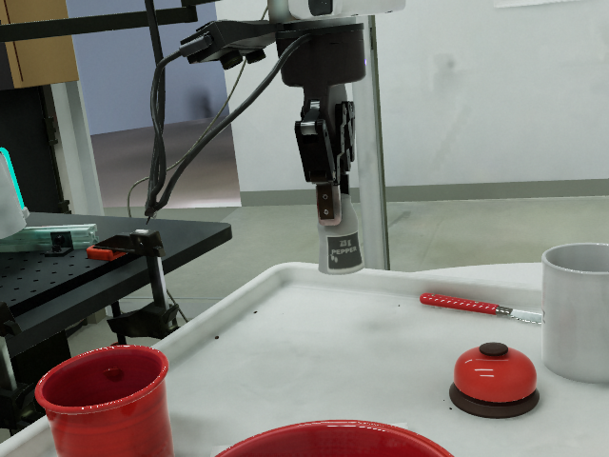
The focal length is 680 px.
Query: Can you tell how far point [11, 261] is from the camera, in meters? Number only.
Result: 0.812
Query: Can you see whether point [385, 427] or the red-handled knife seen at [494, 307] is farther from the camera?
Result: red-handled knife seen at [494, 307]
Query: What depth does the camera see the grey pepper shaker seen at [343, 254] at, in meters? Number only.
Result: 0.632
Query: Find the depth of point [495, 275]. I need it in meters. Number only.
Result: 0.827
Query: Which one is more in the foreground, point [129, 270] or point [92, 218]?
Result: point [129, 270]
